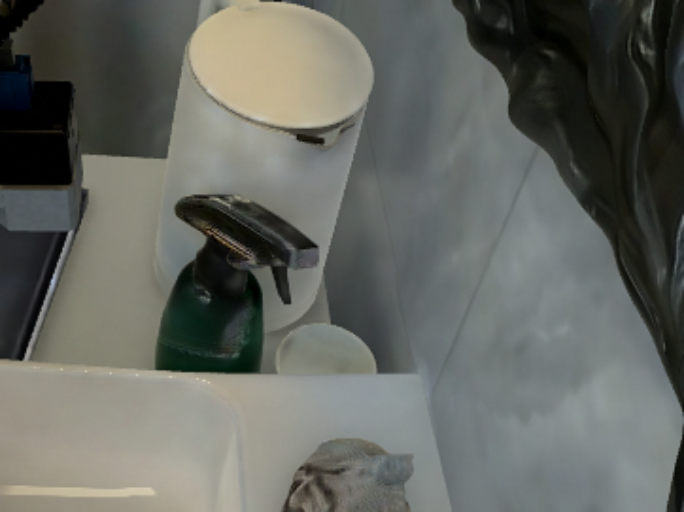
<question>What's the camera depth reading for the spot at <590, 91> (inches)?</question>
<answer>16.8 inches</answer>
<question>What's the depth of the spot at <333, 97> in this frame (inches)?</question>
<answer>28.6 inches</answer>
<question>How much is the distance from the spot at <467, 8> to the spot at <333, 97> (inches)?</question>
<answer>8.1 inches</answer>
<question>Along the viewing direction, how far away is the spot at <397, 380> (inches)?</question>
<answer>27.9 inches</answer>
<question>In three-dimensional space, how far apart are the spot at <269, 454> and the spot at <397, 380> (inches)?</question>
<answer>4.1 inches</answer>
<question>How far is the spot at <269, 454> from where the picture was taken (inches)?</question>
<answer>25.7 inches</answer>
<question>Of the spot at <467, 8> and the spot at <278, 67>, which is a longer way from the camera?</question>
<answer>the spot at <278, 67></answer>
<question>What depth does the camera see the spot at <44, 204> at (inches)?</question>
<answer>14.5 inches</answer>
